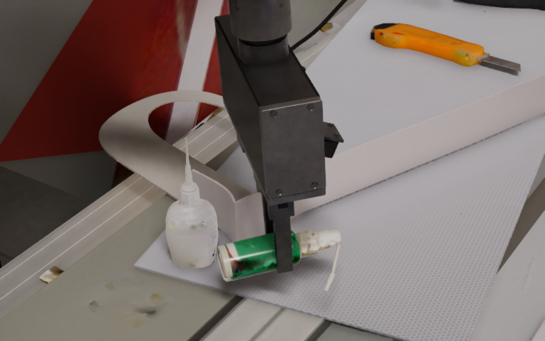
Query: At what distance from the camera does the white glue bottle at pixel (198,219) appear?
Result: 34.9 inches
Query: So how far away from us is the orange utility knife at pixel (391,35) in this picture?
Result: 50.8 inches
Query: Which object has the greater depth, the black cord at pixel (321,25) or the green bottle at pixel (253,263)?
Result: The black cord
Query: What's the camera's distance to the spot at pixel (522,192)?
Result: 40.0 inches
